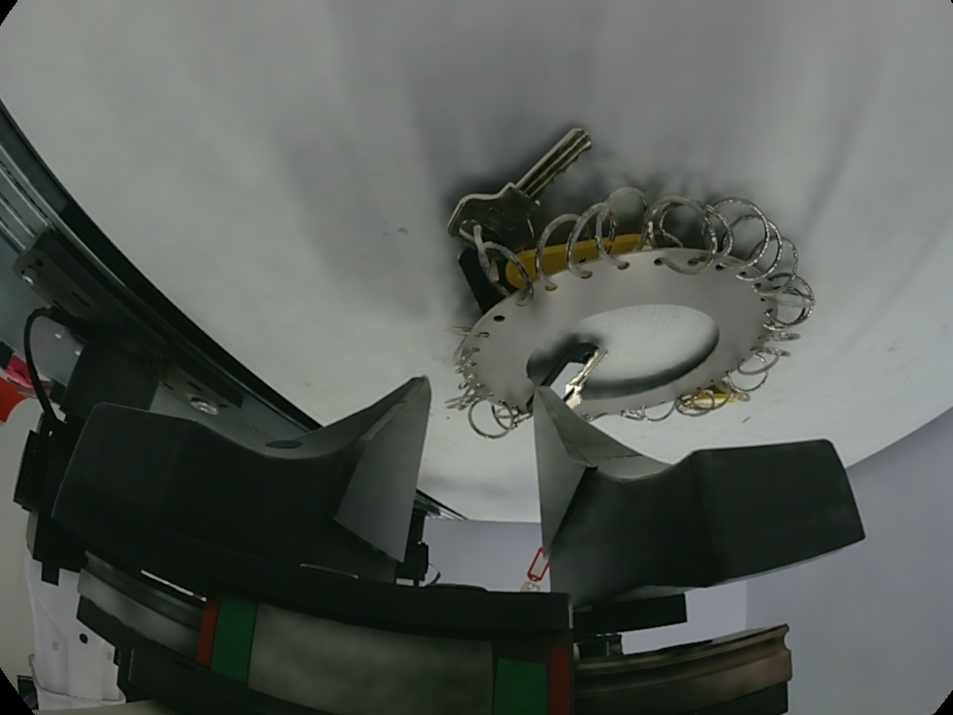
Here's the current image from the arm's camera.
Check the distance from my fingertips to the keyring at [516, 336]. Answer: ~21 millimetres
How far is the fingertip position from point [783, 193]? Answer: ~122 millimetres
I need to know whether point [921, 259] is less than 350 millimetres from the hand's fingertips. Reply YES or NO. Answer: YES
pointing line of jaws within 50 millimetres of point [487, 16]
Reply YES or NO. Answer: NO
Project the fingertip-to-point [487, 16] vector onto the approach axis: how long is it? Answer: ~15 millimetres
